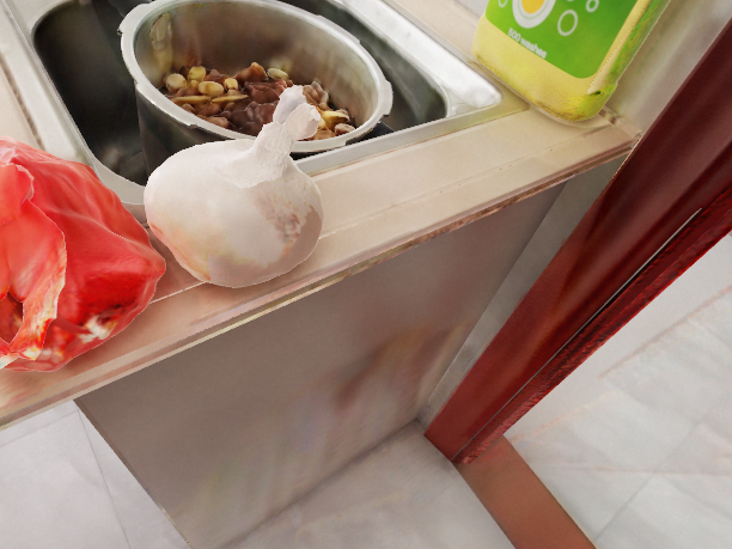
Ranking point (586, 61) and point (293, 20) by distance from the camera, which comes out farther?
point (293, 20)
how much behind point (48, 89) is point (299, 409)
(Unit: m) Digits only.
0.211
Depth estimate for point (413, 73), please. (Unit: m) Digits only.
0.530
Find the depth of point (267, 141). (Unit: m) Digits only.
0.247
